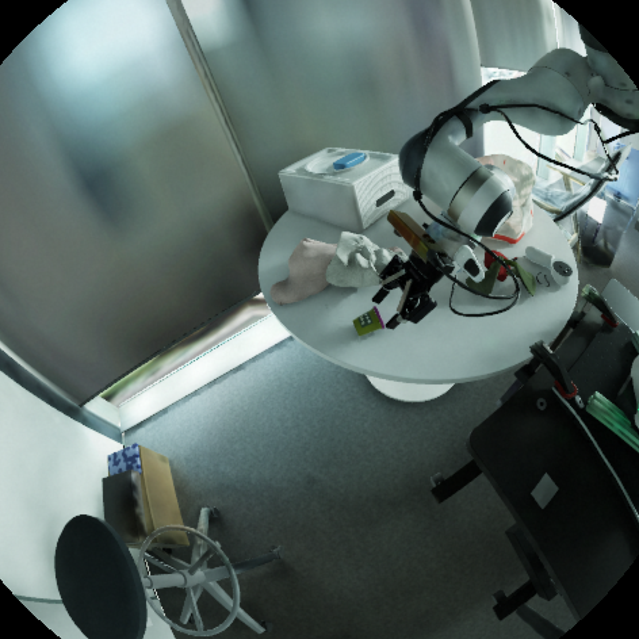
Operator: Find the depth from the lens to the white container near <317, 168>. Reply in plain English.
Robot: Somewhere near 845mm.
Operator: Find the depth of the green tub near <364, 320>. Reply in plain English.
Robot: Somewhere near 543mm.
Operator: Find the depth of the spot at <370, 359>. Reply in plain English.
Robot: Somewhere near 532mm.
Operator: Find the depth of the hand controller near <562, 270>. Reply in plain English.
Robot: Somewhere near 493mm.
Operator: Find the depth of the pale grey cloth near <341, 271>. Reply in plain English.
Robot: Somewhere near 629mm.
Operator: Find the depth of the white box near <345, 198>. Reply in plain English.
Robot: Somewhere near 744mm.
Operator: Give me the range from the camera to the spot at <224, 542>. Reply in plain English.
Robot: Close to 918mm.
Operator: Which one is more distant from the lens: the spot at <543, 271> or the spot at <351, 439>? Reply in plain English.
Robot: The spot at <351, 439> lies farther out.
